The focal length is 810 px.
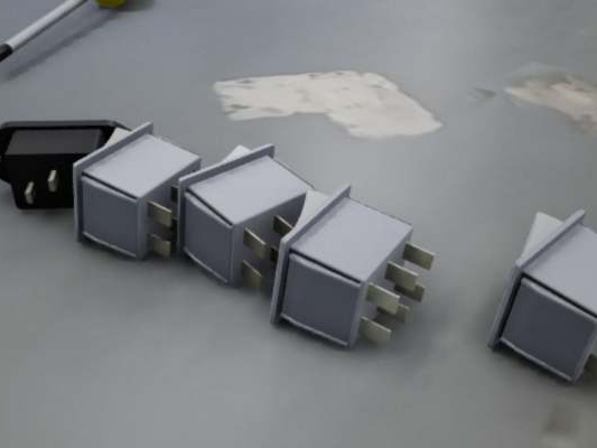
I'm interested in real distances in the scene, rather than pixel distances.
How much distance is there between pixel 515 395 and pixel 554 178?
103mm

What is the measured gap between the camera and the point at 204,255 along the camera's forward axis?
205 millimetres

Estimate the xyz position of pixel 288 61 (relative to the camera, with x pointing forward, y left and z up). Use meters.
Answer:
(0.341, 0.004, 0.068)

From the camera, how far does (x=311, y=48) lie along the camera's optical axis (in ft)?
1.161

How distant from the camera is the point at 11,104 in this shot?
0.299 metres

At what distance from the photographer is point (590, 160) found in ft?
0.873

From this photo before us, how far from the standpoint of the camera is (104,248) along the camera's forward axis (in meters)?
0.219

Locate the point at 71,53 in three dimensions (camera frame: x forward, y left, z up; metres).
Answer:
(0.346, 0.097, 0.073)

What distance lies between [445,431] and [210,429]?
4.7 cm

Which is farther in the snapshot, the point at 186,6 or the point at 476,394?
the point at 186,6

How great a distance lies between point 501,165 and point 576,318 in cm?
10.4

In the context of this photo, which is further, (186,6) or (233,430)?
(186,6)

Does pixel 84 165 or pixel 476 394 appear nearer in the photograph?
pixel 476 394

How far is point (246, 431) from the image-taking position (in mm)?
163

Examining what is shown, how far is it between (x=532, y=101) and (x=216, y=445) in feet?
0.662

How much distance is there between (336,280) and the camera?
0.175 metres

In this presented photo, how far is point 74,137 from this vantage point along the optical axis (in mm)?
231
